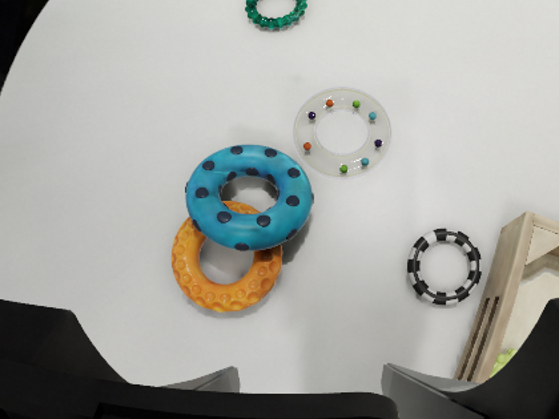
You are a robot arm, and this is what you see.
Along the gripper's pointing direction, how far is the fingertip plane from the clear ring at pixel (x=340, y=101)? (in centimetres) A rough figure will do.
About 25 cm
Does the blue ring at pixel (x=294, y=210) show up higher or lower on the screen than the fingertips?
Higher
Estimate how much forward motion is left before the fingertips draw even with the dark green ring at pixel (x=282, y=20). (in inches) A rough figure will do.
About 13 in
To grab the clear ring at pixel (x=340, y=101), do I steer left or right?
Right
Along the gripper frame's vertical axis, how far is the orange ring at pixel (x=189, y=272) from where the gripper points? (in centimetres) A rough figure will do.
Down by 7 cm
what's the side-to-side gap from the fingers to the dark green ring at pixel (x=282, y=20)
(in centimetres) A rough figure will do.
Left by 2 cm
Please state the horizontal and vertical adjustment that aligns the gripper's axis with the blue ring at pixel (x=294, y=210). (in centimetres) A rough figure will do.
Left by 1 cm / down by 2 cm
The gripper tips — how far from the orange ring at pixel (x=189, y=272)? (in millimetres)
About 188 mm
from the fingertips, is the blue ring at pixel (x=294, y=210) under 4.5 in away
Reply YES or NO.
NO
